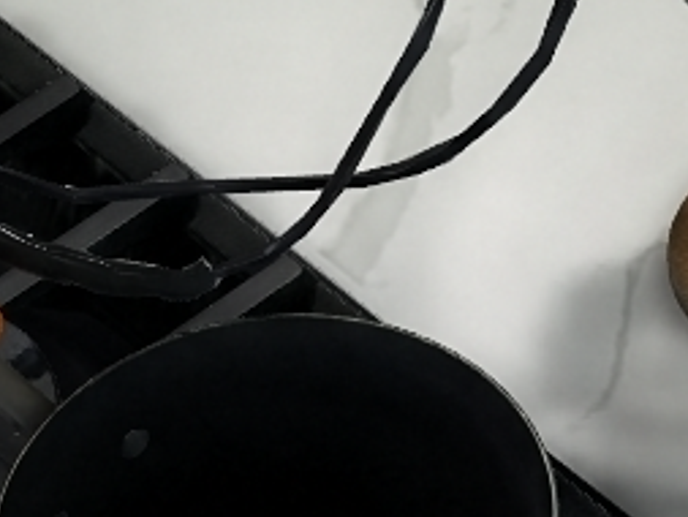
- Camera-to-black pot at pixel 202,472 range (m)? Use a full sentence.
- In camera coordinates, the black pot at pixel 202,472 has a depth of 1.76 metres.
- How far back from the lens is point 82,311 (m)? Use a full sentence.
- The range from the camera to point 82,311 is 1.98 metres.
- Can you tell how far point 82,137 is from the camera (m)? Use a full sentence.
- Point 82,137 sits 1.96 metres from the camera.
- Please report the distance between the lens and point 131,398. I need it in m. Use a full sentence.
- The camera depth at point 131,398 is 1.72 metres.
